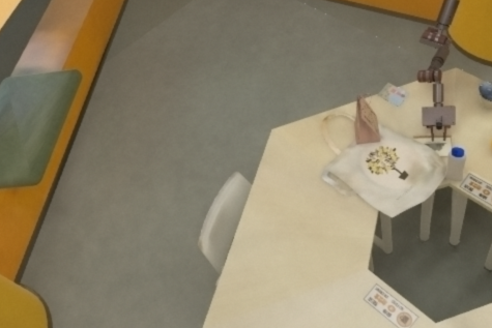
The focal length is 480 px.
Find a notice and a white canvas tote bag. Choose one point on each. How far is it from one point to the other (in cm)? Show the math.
Notice: at (375, 298), depth ~ 183.6 cm
White canvas tote bag: at (374, 173), depth ~ 216.5 cm
Difference in the image plane ~ 45.9 cm
Depth difference = 216.5 - 183.6 = 32.9 cm
Total distance = sqrt(difference in the image plane**2 + depth difference**2) = sqrt(45.9**2 + 32.9**2) = 56.5 cm
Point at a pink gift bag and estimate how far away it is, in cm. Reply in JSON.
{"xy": [368, 133], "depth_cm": 224.0}
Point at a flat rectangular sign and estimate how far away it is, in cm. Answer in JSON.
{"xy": [487, 190], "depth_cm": 203.3}
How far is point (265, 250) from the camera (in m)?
2.028
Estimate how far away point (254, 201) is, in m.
2.185
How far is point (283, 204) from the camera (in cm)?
215.1
